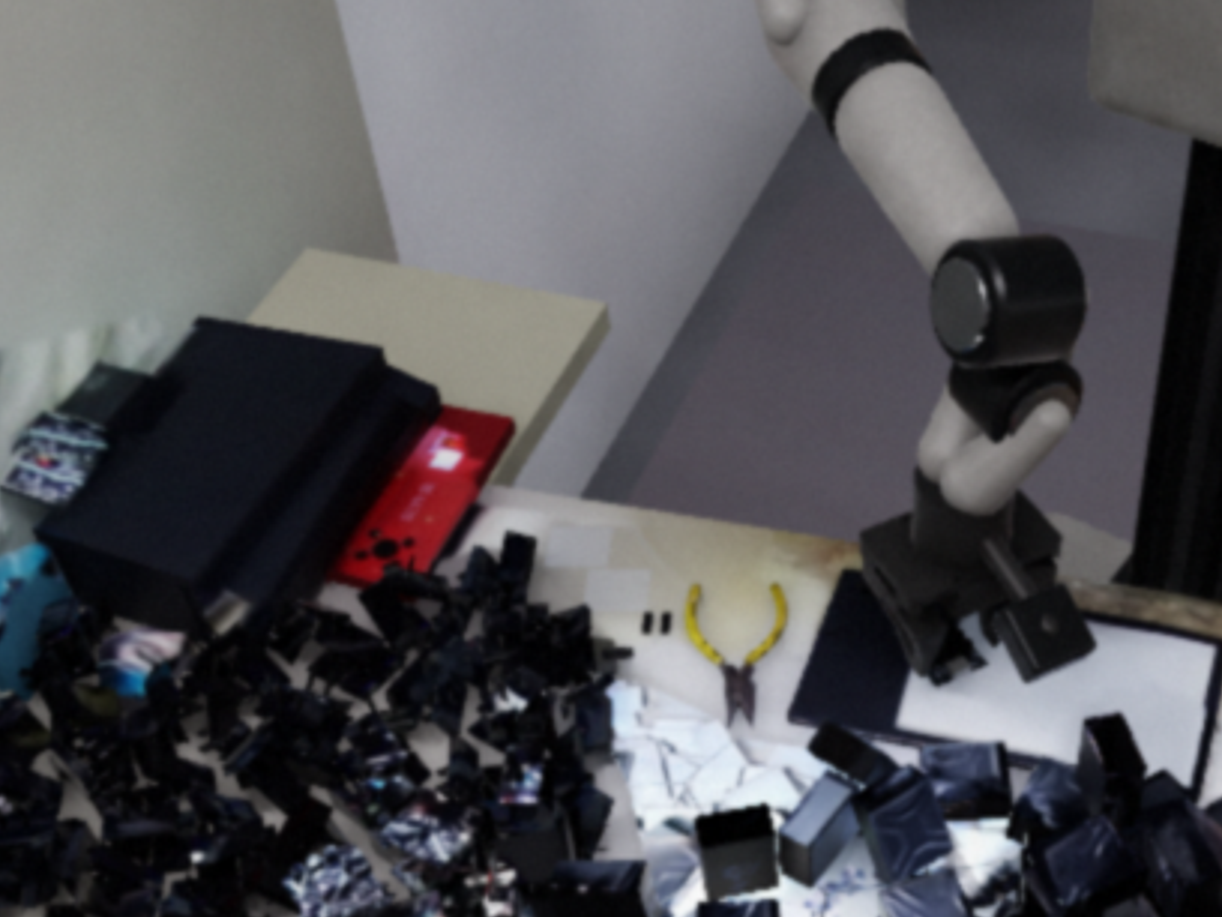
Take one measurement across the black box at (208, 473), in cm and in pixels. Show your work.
Physical size ~ 23.5 cm
Edge pixels: (114, 617), (302, 332)
Apparent size = sqrt((302 - 114)**2 + (617 - 332)**2) = 341 px
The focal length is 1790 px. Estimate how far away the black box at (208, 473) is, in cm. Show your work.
Distance = focal length * physical size / apparent size = 1790 * 23.5 / 341 = 123.4 cm
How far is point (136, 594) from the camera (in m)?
1.139
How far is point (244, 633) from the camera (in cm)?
110.8
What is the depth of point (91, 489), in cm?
114.6
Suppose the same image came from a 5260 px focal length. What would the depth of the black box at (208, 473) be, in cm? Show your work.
Distance = focal length * physical size / apparent size = 5260 * 23.5 / 341 = 362.5 cm
